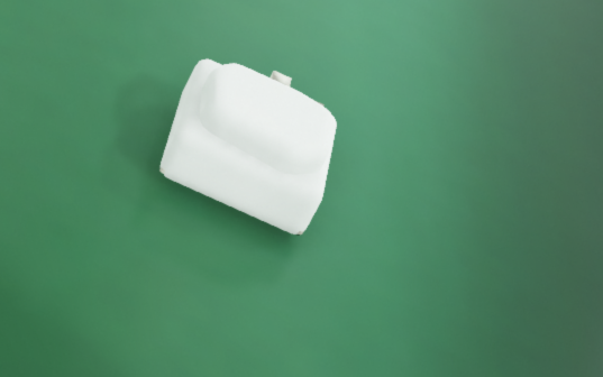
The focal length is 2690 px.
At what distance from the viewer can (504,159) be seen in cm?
73.7

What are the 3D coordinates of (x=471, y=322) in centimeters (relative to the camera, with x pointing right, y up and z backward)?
(4.2, -3.3, -66.2)

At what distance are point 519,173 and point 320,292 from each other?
11.0 cm

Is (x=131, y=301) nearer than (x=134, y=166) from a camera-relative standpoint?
Yes

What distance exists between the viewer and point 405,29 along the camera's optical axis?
0.77m

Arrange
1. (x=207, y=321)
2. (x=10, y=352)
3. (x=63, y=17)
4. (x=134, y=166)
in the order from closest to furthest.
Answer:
1. (x=10, y=352)
2. (x=207, y=321)
3. (x=134, y=166)
4. (x=63, y=17)

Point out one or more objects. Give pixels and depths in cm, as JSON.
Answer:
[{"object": "white block", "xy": [240, 138], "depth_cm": 64.6}]

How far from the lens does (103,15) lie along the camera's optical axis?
705 mm

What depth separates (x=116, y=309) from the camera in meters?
0.60

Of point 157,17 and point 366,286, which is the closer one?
point 366,286

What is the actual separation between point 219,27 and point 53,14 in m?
0.05

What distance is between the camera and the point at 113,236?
2.047 ft

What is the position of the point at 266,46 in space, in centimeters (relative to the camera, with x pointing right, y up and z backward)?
(-0.9, 3.9, -73.0)

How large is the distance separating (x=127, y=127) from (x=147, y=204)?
0.103 feet

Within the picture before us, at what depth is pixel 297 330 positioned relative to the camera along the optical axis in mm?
626

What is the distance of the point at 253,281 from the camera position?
24.97 inches

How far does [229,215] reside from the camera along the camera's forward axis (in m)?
0.65

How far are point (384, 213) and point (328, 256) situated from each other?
0.03 meters
